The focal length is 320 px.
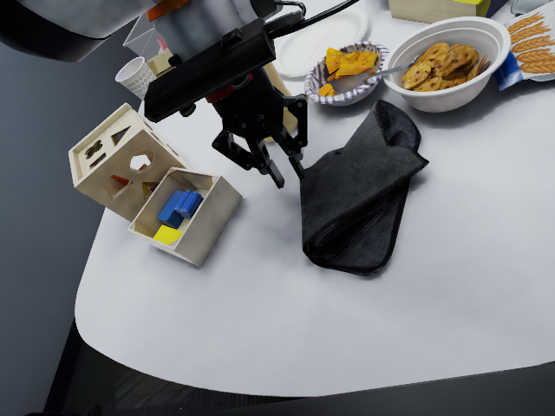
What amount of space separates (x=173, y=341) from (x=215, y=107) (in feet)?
1.038

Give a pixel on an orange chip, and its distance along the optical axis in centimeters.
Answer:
[369, 60], 52.1 centimeters

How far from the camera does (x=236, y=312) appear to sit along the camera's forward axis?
41.8 cm

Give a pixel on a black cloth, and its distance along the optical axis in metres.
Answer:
(371, 209), 0.385 metres

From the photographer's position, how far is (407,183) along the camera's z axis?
39.4 cm

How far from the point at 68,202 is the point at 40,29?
1.887m

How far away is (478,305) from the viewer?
0.291 m

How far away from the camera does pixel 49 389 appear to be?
146.1cm

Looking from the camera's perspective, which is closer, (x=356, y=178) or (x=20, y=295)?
(x=356, y=178)

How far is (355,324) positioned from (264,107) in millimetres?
266

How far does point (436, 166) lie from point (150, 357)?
461 mm

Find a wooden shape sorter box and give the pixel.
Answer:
(93, 184)

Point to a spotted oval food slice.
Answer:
(407, 81)

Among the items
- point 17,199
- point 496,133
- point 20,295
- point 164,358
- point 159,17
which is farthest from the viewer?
point 17,199

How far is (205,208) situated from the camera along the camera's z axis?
1.565 feet

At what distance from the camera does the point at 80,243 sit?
181.0cm

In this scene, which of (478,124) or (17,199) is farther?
(17,199)

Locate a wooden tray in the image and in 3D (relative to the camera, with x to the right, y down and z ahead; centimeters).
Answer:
[216,191], at (-9.2, -2.6, 48.7)

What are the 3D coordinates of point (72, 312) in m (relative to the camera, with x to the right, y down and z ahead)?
(-1.025, 0.525, 1.654)

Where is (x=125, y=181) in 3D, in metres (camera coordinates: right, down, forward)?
(-0.300, -0.052, 0.646)

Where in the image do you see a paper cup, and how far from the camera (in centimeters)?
[140,81], 79.6 centimeters

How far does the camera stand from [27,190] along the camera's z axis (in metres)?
1.655

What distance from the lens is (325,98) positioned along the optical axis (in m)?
0.508
